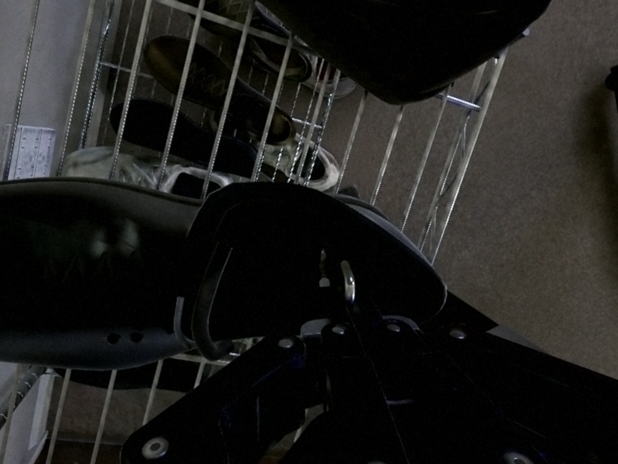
Measured from the camera, pixel (180, 386) is 26.9 in away.
From the viewpoint, pixel (278, 257) is farther than the metal hook at pixel (346, 266) by approximately 3.2 in.
Of the two, the wire shoe rack at pixel (234, 24) and pixel (100, 27), the farther is pixel (100, 27).
